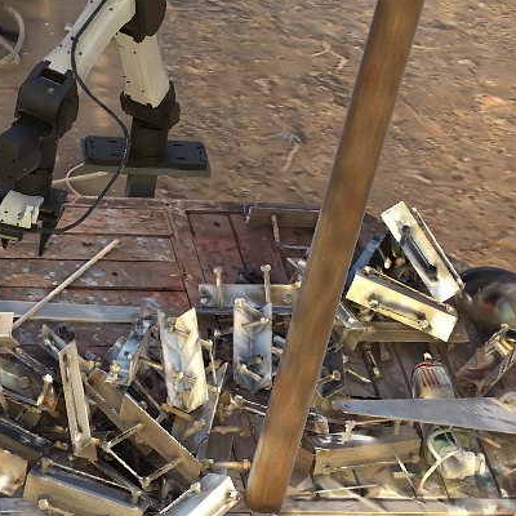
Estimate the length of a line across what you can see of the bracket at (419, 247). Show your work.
Physical size ≈ 17.2 cm
Endpoints: (392, 206), (452, 296)
Apparent size = sqrt((452 - 392)^2 + (296 - 206)^2) = 108 px
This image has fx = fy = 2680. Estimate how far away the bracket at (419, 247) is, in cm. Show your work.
Distance = focal length * physical size / apparent size = 2680 * 17.2 / 108 = 426.8 cm
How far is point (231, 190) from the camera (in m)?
5.668
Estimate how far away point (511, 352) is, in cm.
410.8
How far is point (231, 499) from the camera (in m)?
3.638
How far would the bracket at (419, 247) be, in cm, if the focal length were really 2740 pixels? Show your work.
Distance = focal length * physical size / apparent size = 2740 * 17.2 / 108 = 436.4 cm
